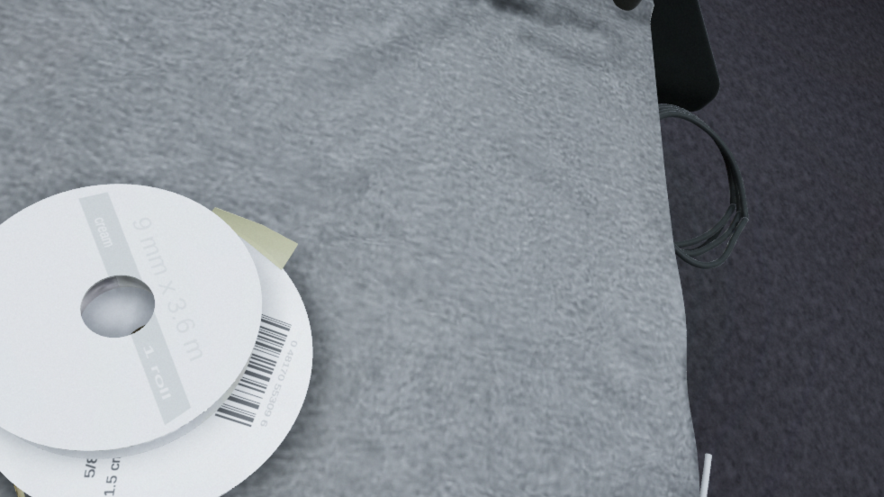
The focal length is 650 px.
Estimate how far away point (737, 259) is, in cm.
138.7
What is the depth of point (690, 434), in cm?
30.2
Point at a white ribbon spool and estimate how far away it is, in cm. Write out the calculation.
Location: (21, 365)
Endpoints: (48, 451), (157, 188)
Size in the image = sqrt((157 - 48)**2 + (451 - 188)**2) = 285 px
Actual size ~ 8.2 cm
Distance = focal length * actual size / size in the image = 650 * 8.2 / 285 = 18.7 cm
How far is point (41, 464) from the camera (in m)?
0.185
